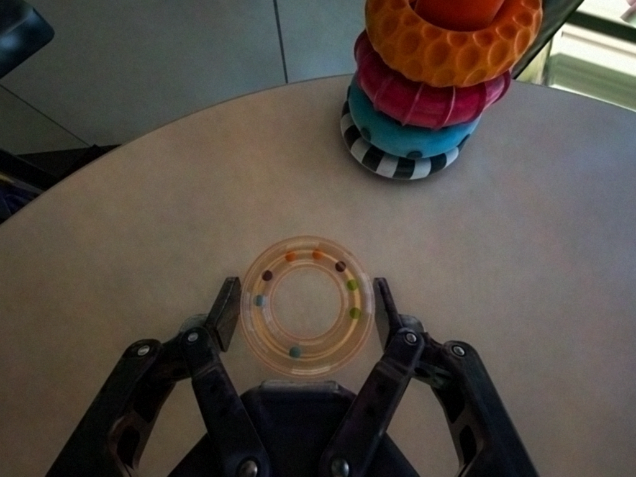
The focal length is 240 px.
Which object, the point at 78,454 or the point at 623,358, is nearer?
the point at 78,454

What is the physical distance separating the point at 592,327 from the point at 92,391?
1.165 feet

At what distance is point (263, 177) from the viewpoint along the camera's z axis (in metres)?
0.205

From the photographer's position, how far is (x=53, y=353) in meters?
0.169

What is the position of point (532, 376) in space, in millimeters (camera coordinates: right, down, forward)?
(148, 96, 166)

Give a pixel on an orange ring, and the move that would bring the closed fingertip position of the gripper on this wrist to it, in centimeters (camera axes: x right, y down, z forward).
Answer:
[402,53], offset (4.8, -11.4, -4.4)

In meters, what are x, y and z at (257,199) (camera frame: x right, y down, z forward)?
(-0.051, -0.033, 0.200)

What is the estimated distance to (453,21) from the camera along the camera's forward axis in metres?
0.114

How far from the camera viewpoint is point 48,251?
188mm

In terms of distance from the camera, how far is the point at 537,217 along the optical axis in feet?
0.642

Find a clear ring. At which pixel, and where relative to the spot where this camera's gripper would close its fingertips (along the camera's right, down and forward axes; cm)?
[307, 248], offset (0.1, -1.8, -1.6)

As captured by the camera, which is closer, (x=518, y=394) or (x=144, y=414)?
(x=144, y=414)

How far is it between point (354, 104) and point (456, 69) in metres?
0.071

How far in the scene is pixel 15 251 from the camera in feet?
0.617

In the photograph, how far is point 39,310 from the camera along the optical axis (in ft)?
0.580

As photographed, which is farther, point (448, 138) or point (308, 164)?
point (308, 164)

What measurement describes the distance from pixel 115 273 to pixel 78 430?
0.137m

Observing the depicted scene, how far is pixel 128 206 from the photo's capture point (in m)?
0.198

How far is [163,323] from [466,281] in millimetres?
228
